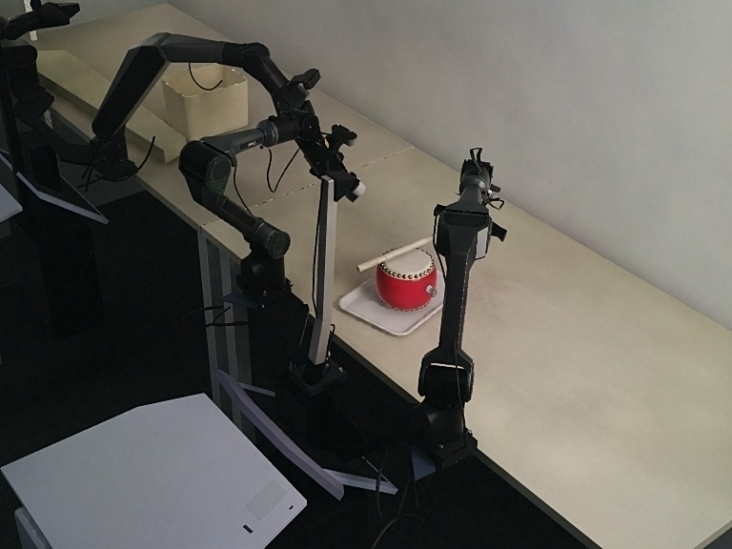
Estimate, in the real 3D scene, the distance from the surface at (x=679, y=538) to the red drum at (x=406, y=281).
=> 0.79 meters
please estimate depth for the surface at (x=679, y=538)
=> 1.83 meters
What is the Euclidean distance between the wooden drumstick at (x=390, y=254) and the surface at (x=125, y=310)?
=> 1.56 meters
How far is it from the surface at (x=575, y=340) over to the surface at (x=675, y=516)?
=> 0.51 meters
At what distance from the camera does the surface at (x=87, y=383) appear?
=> 3.29 meters
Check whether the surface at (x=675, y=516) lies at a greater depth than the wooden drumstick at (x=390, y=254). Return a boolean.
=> false
